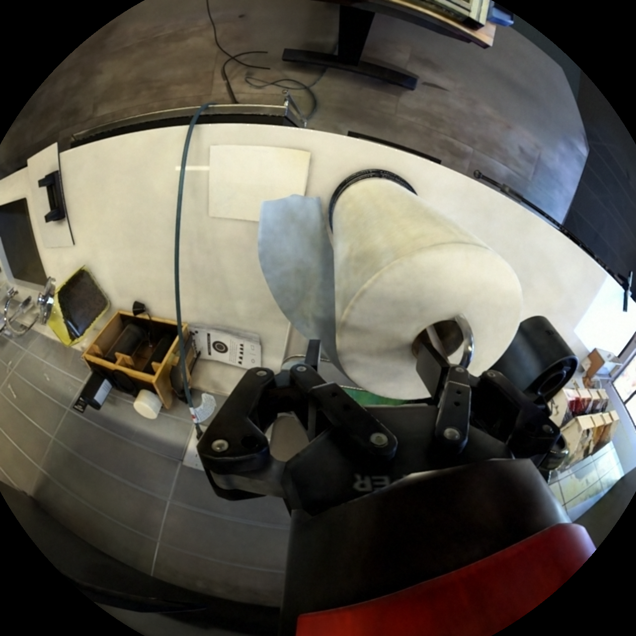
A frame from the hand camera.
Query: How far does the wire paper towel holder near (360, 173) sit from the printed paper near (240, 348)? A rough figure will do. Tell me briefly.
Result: approx 49 cm
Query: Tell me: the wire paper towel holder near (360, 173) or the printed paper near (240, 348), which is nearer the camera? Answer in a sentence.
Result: The nearer one is the wire paper towel holder.
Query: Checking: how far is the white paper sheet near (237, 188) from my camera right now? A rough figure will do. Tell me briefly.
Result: Somewhere near 39 cm.
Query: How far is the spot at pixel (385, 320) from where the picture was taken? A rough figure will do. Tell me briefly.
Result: About 15 cm from the camera.
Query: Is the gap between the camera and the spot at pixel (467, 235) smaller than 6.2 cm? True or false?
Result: False
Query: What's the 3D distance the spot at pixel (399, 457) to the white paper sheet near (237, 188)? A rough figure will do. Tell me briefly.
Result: Estimated: 45 cm.
